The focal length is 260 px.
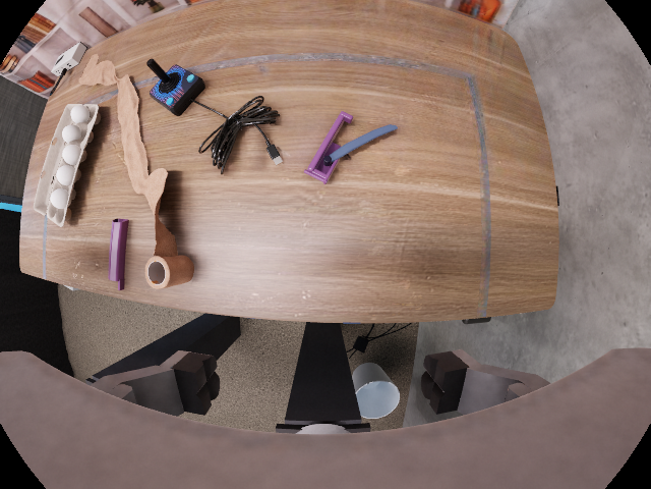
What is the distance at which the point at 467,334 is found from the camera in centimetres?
76.6

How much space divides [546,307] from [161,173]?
788 mm

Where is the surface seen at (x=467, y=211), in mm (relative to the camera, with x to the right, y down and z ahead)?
(244, -57, 390)

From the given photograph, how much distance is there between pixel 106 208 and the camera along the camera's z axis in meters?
0.38

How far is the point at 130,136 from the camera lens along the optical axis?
0.38m

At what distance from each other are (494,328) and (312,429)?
586 mm

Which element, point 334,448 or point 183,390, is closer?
point 334,448

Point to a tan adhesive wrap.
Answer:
(158,272)

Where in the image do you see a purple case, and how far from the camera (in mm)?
[119,232], 359 mm

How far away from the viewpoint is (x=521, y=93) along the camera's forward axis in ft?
1.30

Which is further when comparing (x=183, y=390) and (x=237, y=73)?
(x=237, y=73)

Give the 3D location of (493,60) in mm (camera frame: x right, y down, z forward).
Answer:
(395, -431, 397)

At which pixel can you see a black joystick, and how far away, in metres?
[174,82], 0.351 metres

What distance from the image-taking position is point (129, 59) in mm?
389

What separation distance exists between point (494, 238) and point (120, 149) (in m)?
0.75

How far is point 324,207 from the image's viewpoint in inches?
15.27

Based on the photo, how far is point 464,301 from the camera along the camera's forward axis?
1.274 feet

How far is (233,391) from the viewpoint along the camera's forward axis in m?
1.23

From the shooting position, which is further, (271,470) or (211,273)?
(211,273)

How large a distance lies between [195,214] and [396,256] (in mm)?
333

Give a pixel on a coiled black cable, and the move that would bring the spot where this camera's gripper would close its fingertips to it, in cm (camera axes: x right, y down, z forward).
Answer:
(222,137), offset (-16.8, -22.5, 28.7)
